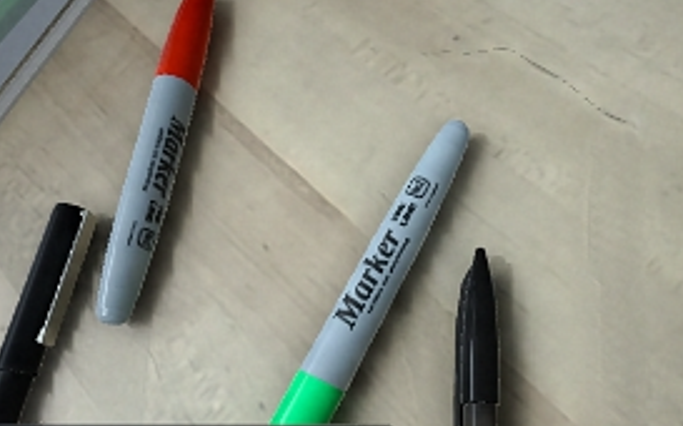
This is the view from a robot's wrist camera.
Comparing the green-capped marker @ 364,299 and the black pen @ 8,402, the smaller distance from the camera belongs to the green-capped marker.
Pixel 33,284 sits 0.189 metres from the camera.
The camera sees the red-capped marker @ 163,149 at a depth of 0.198 metres.
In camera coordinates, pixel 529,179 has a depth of 0.159 metres.
